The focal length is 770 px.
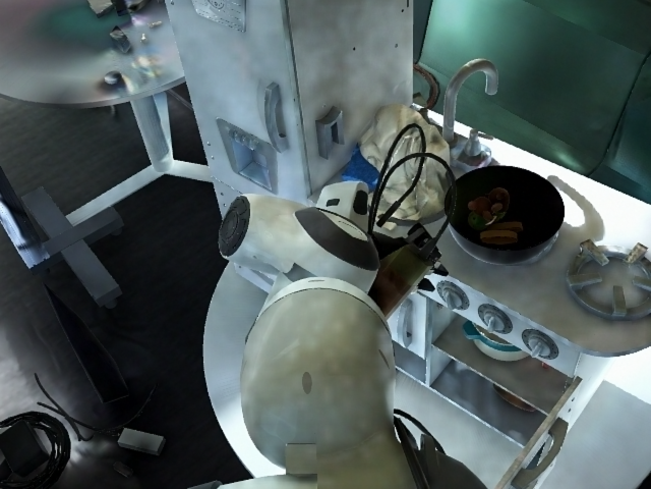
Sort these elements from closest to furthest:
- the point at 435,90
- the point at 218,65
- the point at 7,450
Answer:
the point at 218,65 → the point at 7,450 → the point at 435,90

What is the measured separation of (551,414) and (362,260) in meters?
0.477

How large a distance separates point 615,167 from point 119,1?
1.682 meters

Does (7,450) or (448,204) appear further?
(7,450)

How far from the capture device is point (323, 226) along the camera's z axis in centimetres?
78.4

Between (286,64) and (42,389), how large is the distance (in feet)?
5.835

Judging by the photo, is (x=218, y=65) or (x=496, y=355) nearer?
(x=218, y=65)

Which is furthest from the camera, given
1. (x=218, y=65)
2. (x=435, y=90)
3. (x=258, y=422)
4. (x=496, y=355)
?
(x=435, y=90)

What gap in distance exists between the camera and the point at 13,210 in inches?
99.98

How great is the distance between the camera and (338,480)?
44.3cm

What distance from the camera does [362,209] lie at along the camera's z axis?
0.922 meters

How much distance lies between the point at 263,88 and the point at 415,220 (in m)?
0.317

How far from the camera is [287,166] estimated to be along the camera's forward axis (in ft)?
4.144

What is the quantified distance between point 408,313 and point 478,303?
0.531 feet

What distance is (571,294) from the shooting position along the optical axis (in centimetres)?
110.8

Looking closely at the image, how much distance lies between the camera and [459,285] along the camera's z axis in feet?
3.769

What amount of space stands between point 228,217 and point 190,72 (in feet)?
1.700

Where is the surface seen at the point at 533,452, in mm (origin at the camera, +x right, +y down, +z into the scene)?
(294, 294, 1086)

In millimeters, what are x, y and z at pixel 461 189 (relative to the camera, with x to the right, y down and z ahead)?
(206, -83, 1166)

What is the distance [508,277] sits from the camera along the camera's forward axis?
1.138m

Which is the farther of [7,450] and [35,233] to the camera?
[35,233]

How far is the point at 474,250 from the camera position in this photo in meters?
1.081

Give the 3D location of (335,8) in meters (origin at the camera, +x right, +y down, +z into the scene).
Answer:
(0.014, -0.338, 1.103)
